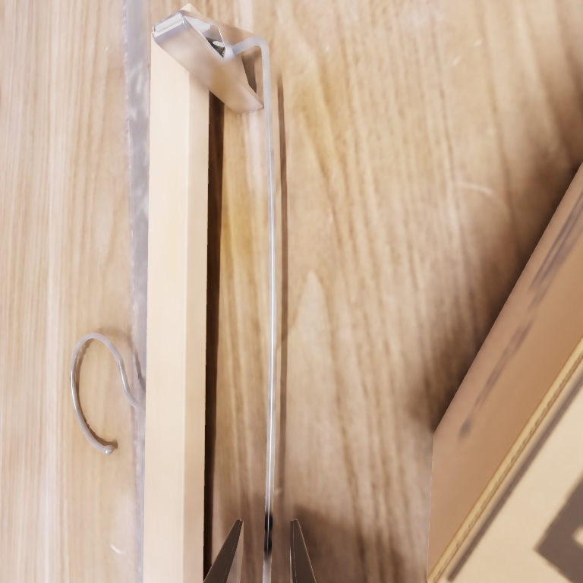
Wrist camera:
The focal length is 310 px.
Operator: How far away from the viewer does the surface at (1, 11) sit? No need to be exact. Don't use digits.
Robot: twenty-eight centimetres
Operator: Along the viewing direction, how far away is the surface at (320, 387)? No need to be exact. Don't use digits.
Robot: twelve centimetres
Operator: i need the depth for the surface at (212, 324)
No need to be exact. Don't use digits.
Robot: fifteen centimetres
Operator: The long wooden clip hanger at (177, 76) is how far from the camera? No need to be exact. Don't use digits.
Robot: thirteen centimetres
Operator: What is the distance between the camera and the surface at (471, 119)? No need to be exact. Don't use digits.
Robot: eleven centimetres
